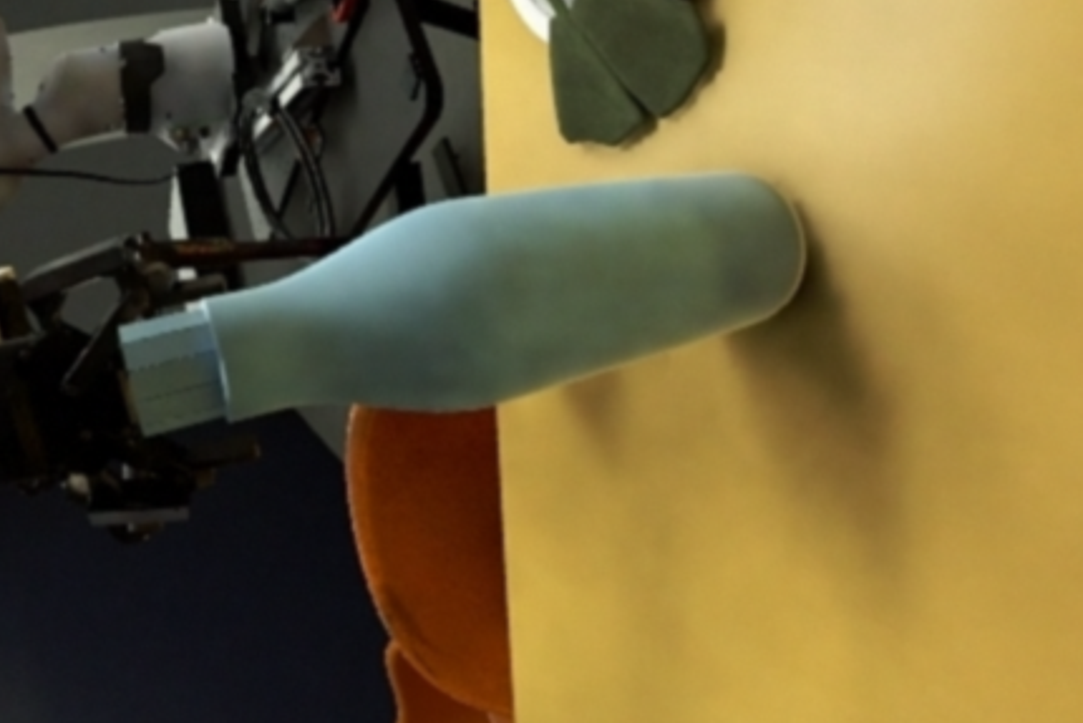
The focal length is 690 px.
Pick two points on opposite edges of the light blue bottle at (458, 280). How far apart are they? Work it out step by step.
Actual size: about 6.5 cm
Opposite edges: (439, 202), (490, 405)
Size in pixels = sqrt((490 - 439)^2 + (405 - 202)^2) = 209 px
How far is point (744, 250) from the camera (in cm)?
25.2
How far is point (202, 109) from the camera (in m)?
0.74
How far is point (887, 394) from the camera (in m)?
0.26
